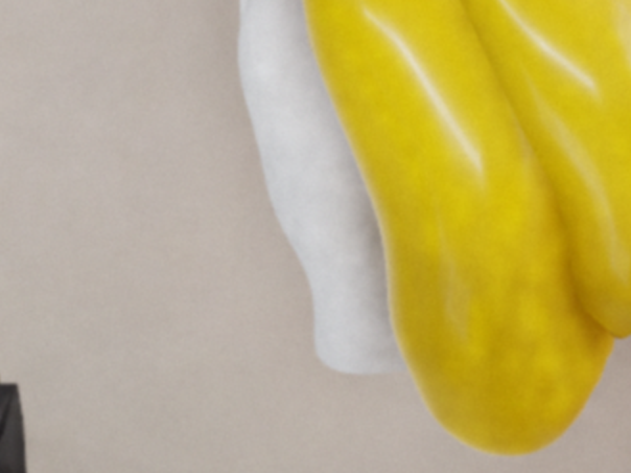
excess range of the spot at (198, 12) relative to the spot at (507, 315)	2.5 inches.
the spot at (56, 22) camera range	9.8 inches.
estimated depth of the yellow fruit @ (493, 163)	6.9 inches.
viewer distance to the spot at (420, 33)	6.9 inches.
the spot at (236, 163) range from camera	10.3 inches.
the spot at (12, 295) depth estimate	11.2 inches.
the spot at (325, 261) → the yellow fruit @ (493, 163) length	1.6 inches.
